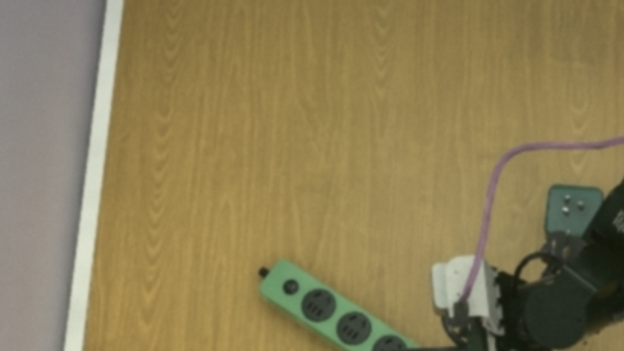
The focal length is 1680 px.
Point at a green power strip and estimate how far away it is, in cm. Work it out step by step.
Position in the image: (297, 298)
Endpoints: (321, 337), (346, 298)
Size in the image = √((346 − 321)² + (337 − 298)²) = 46 px
Physical size ≈ 4.9 cm
Distance from the camera = focal length × physical size ÷ size in the image = 1680 × 4.9 ÷ 46 = 179.0 cm
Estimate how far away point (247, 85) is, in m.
1.864
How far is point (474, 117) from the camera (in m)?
1.820
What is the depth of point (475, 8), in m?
1.865
